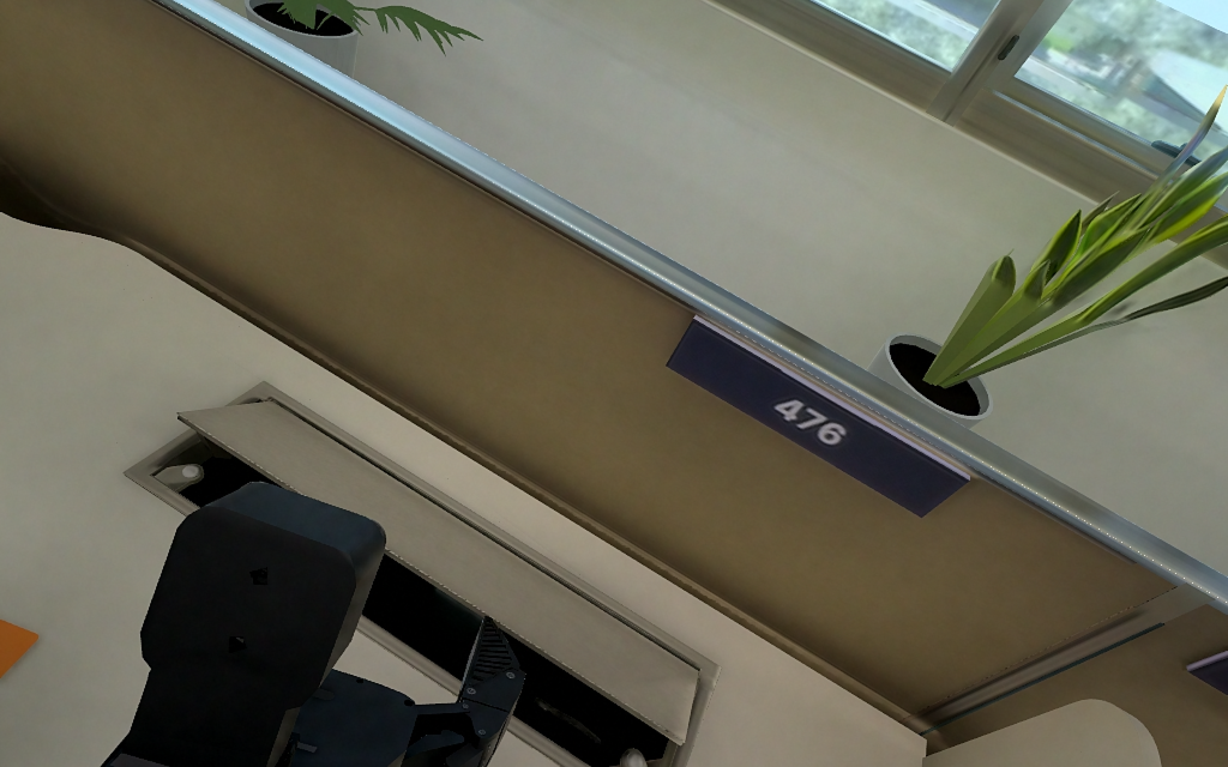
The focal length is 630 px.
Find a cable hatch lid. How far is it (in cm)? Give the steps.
Pixel: (572, 635)
Opposite edges: (224, 406), (690, 709)
Span in pixels = sqrt((690 - 224)^2 + (709 - 406)^2) = 556 px
True span ≈ 46.1 cm
Distance from the camera = focal length * true span / span in pixels = 630 * 46.1 / 556 = 52.2 cm
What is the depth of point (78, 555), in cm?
45.7
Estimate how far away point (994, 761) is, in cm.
48.2
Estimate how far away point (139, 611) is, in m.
0.445
